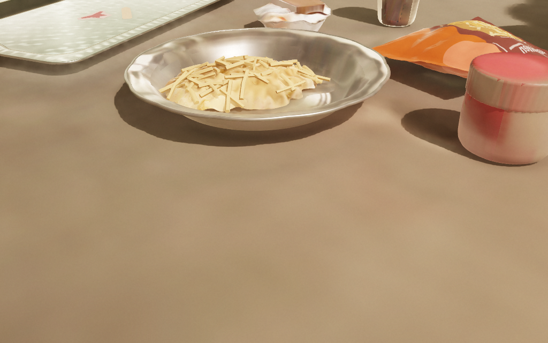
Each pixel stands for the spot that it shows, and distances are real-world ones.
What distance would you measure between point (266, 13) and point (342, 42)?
0.357 feet

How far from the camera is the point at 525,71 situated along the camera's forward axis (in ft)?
0.89

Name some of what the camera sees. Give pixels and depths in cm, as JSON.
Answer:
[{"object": "red lidded jar", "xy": [484, 133], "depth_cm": 28.2}]

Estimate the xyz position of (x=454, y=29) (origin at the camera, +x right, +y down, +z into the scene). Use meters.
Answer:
(0.138, -0.109, 0.394)

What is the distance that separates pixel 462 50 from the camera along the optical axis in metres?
0.37

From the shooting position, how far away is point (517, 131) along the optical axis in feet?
0.89

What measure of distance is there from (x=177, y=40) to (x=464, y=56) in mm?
220

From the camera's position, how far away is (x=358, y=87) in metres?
0.35

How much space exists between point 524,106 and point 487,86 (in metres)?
0.02

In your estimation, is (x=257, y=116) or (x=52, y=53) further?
(x=52, y=53)

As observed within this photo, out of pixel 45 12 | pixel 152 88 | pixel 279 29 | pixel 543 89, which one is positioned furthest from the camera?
pixel 45 12

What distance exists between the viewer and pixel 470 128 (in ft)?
0.95

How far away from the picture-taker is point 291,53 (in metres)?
0.42

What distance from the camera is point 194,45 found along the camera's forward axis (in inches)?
16.32

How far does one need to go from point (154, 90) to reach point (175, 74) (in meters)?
0.06

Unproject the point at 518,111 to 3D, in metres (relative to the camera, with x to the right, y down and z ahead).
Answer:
(0.127, -0.031, 0.267)

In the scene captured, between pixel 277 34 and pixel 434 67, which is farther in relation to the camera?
pixel 277 34

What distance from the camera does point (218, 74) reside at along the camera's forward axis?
0.36 m
